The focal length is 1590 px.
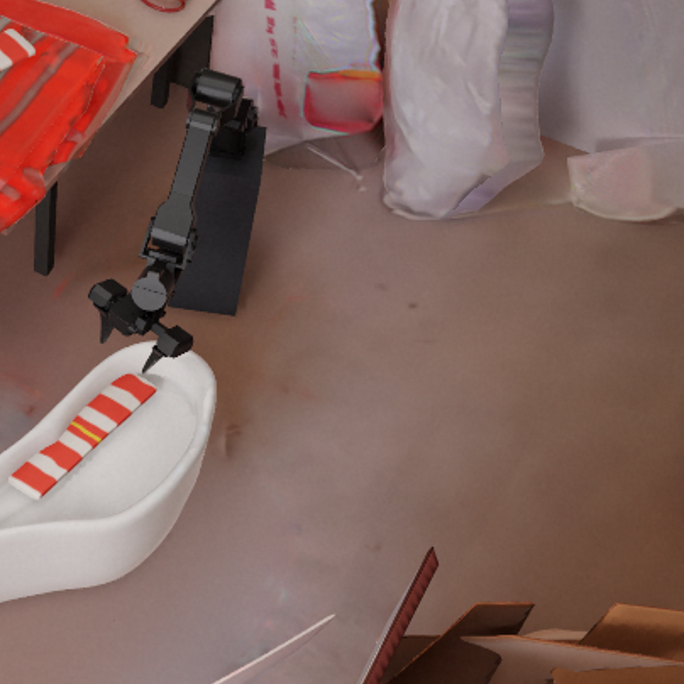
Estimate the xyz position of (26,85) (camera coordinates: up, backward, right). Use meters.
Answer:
(0.471, -2.928, -0.579)

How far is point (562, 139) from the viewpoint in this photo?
3.75m

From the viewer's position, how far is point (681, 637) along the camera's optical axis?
2.19 m

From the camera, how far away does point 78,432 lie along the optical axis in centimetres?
280.2

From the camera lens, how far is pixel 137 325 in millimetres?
2579

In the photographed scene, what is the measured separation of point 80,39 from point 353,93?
26.91 inches

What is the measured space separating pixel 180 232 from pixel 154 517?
522 millimetres

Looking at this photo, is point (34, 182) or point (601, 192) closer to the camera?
point (34, 182)

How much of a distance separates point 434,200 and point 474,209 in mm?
106

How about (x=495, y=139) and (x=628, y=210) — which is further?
(x=628, y=210)

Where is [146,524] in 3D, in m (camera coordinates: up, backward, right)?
(-0.313, -2.748, -0.336)

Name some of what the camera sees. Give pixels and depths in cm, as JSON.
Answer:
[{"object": "tall white filled sack", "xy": [439, 78], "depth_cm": 332.2}, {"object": "reddish-brown flat strip", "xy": [398, 627], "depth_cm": 201.0}, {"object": "brown cardboard", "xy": [447, 683], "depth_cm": 239.7}]

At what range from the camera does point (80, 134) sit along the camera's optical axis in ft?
9.64

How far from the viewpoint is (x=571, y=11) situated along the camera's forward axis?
3.47 m

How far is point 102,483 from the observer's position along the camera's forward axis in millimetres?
2783

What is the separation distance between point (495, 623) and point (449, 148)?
4.904ft

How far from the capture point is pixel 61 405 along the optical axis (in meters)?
2.78

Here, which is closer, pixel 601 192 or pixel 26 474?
pixel 26 474
